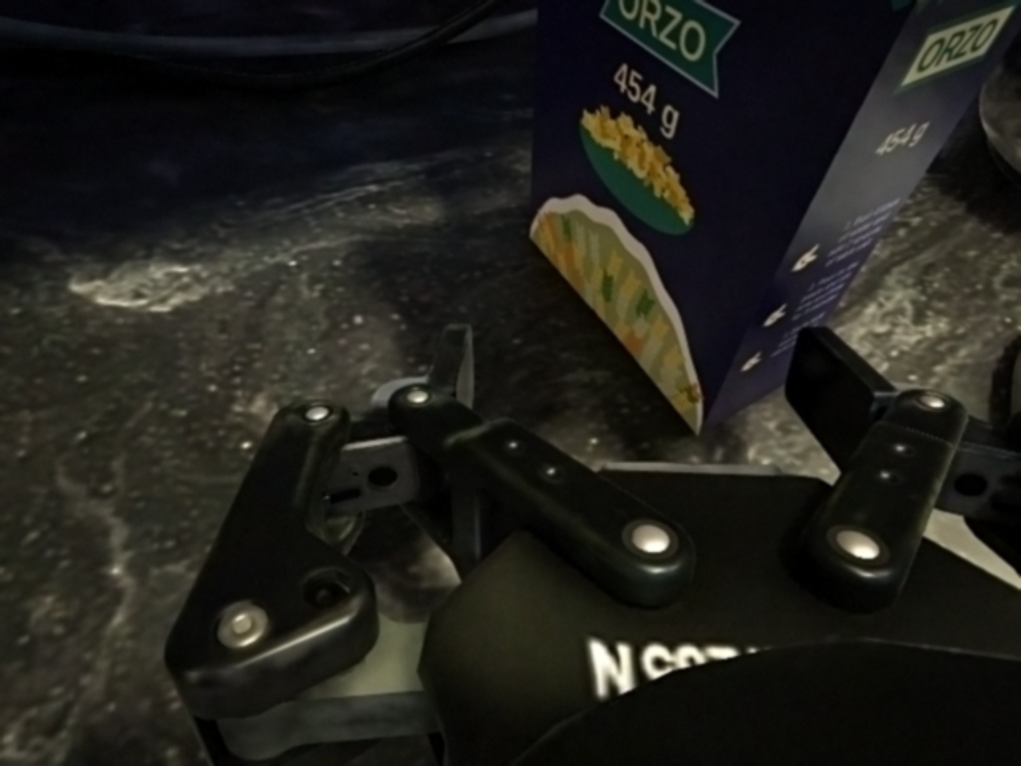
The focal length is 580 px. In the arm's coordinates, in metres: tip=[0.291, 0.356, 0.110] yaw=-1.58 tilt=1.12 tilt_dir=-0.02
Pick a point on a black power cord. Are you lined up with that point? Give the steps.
Black power cord: pixel (176, 72)
Going straight down, the gripper lands at: (607, 398)
Gap right in the image ≈ -0.211 m
Gap up in the image ≈ 0.195 m
Image right, in the arm's axes = (cos(yaw), sin(yaw)) = (cos(-1.58), sin(-1.58)) = (-0.009, -1.000)
Image up, in the arm's axes = (-sin(yaw), cos(yaw)) = (1.000, -0.009)
Move = gap right * image right + gap up * image up = -0.211 * (-0.009, -1.000) + 0.195 * (1.000, -0.009) = (0.197, 0.209) m
Target = tip + move = (0.291, 0.356) + (0.197, 0.209) = (0.488, 0.565) m
Distance to move = sqrt(0.197^2 + 0.209^2) = 0.287 m
Lined up (within 0.02 m)? 0.287 >= 0.02, so no
